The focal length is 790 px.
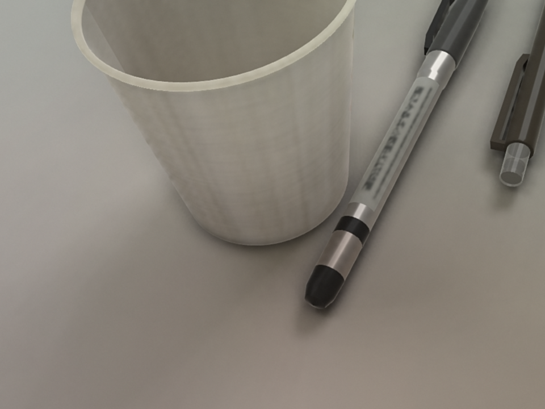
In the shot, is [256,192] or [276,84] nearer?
[276,84]

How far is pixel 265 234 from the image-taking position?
22.1 cm

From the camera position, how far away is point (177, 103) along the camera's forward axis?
173 mm

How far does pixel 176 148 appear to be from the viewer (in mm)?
192

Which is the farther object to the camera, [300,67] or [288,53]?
[288,53]

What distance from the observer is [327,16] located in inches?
8.47

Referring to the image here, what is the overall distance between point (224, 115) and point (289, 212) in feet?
0.15

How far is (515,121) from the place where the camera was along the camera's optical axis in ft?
0.75

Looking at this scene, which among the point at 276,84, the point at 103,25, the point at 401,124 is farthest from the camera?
the point at 401,124

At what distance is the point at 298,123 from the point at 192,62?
0.06 metres

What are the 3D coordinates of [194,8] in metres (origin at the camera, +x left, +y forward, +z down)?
(0.022, 0.225, -0.056)

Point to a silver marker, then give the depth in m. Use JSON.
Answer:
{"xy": [443, 58], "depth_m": 0.247}

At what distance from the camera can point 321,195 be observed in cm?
21.7

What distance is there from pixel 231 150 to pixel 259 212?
0.03 m

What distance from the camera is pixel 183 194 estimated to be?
0.716 feet

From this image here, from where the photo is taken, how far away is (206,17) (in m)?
0.23

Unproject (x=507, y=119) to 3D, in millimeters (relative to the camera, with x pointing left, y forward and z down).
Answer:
(-70, 235, -25)
